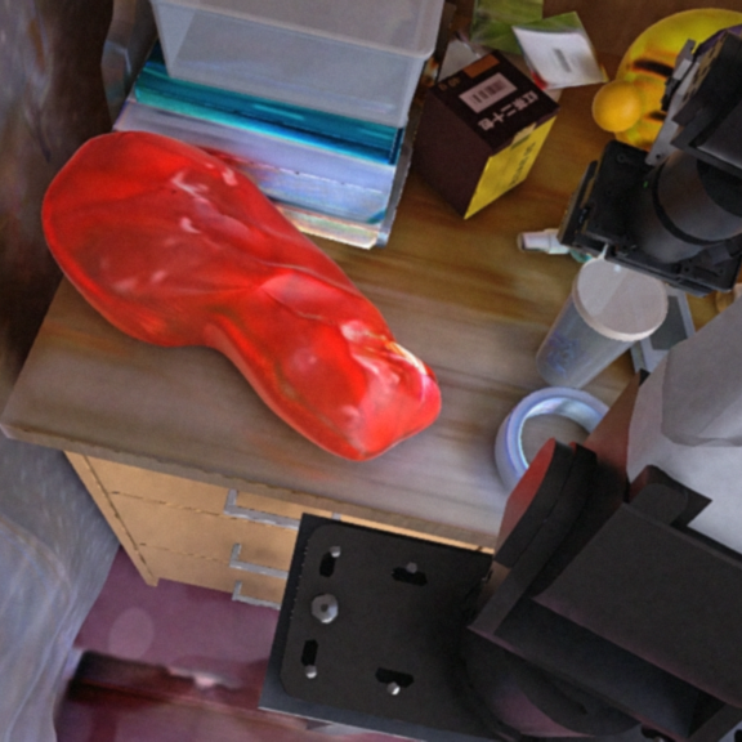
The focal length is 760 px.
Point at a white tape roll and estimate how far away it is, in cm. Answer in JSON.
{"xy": [582, 401], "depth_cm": 56.3}
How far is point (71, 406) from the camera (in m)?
0.533
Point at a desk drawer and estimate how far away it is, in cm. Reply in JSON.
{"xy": [247, 541], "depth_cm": 84.1}
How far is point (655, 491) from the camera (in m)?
0.182
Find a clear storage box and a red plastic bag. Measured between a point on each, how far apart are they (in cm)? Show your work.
Clear storage box: pixel (362, 83), depth ~ 53.2 cm
Red plastic bag: pixel (151, 267), depth ~ 49.9 cm
Offset across the image ~ 19.2 cm
Depth offset = 53.2 - 49.9 = 3.3 cm
Straight-line distance = sqrt(offset across the image**2 + depth offset**2) = sqrt(19.2**2 + 3.3**2) = 19.5 cm
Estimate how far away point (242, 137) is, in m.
0.566
